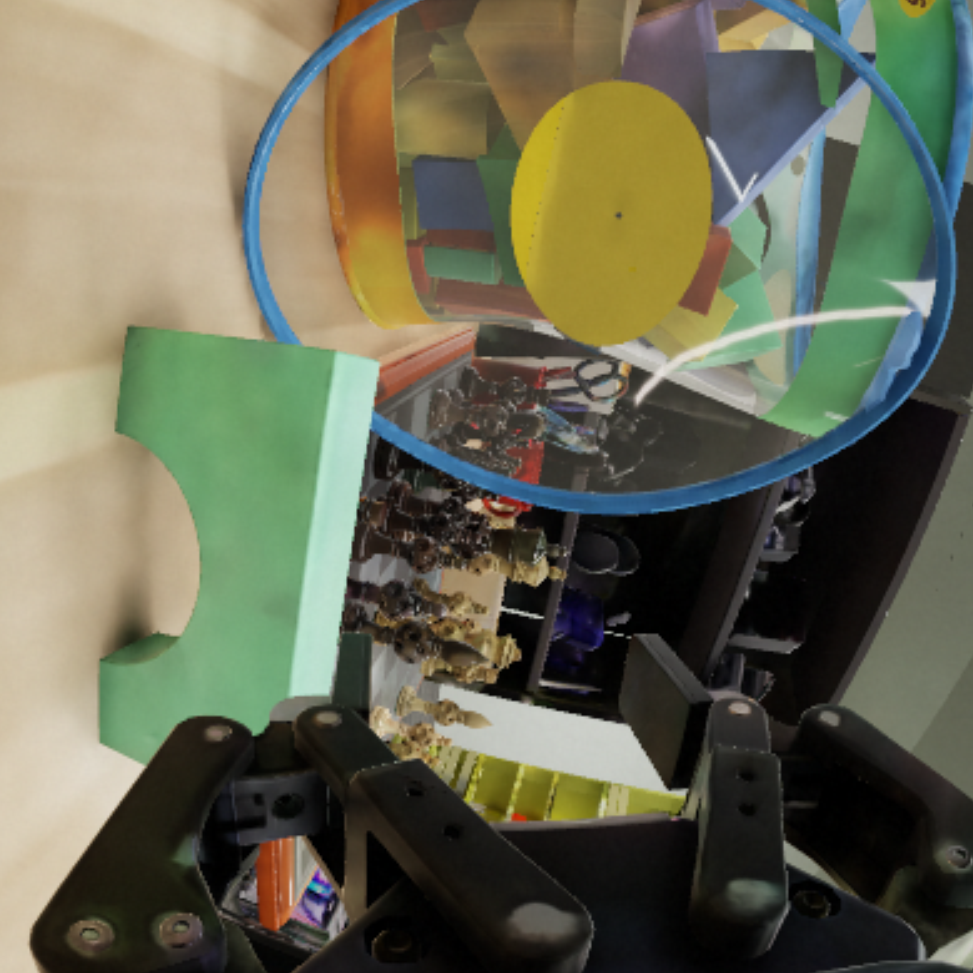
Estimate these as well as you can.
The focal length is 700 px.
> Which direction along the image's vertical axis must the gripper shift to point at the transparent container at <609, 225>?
up
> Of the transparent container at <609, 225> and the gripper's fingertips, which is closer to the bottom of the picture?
the gripper's fingertips
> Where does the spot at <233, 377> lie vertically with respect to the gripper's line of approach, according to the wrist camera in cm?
up 6.7
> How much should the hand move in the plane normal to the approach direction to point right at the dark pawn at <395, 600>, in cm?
left 2.0 / down 4.9
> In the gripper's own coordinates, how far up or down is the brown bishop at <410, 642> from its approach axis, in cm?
down 9.4
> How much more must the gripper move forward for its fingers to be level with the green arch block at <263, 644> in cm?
3.6
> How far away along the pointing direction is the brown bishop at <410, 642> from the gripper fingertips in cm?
21.8
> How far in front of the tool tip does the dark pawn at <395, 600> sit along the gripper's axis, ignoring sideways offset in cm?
17.2
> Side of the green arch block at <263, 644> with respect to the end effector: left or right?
left
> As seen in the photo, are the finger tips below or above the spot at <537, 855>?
above
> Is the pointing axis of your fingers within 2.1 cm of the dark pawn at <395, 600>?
no
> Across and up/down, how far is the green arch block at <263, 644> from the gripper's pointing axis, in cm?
left 6.3 / down 1.1
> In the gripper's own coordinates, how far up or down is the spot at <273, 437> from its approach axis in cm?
up 5.0
